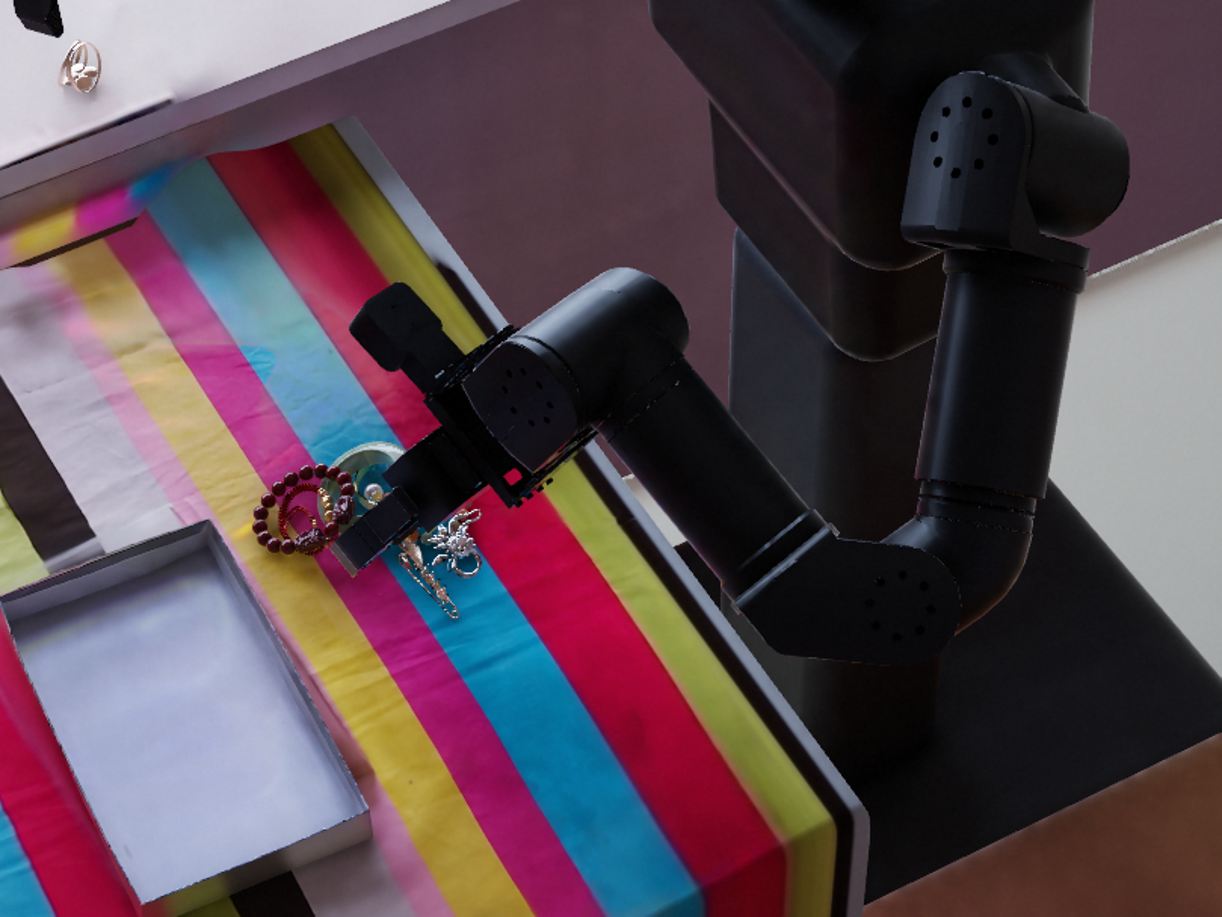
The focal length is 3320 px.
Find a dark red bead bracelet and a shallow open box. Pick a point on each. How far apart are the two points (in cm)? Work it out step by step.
Dark red bead bracelet: at (289, 547), depth ≈ 252.4 cm
Shallow open box: at (177, 765), depth ≈ 241.1 cm
Offset across the image ≈ 16.9 cm
Depth offset = 252.4 − 241.1 = 11.3 cm
Distance = √(offset across the image² + depth offset²) = √(16.9² + 11.3²) = 20.3 cm
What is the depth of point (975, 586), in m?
2.12
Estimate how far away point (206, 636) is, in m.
2.49
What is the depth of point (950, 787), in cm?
289.7
